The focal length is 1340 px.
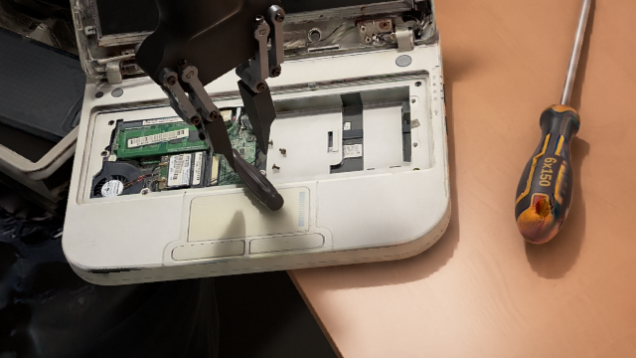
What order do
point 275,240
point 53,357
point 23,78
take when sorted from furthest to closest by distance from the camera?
1. point 23,78
2. point 53,357
3. point 275,240

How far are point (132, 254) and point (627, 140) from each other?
0.341 m

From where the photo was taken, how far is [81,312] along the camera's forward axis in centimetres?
137.0

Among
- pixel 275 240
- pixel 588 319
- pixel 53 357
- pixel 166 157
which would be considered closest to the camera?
pixel 588 319

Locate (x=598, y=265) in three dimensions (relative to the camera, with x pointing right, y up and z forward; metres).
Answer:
(0.176, -0.054, 0.841)

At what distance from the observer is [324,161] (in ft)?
3.058

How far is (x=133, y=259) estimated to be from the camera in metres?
0.883

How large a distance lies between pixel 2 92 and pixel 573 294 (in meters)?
0.845

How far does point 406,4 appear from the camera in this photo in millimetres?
958

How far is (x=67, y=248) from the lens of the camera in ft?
2.950

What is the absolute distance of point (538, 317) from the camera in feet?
2.698

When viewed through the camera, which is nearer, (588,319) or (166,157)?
(588,319)

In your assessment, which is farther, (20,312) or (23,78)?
(23,78)

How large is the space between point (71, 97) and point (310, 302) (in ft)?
2.240

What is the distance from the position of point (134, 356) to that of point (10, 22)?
47.5 centimetres

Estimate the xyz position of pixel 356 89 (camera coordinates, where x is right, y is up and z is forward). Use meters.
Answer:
(0.027, 0.063, 0.954)

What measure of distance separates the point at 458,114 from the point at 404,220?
0.394 feet

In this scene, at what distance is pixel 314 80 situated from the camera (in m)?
0.960

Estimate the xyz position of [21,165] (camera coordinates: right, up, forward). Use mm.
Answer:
(-305, 14, 1378)

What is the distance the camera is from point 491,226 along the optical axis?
0.877 metres

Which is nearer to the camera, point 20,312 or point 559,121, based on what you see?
point 559,121

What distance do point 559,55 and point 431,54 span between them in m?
0.096

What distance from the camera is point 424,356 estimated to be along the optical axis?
0.818 metres
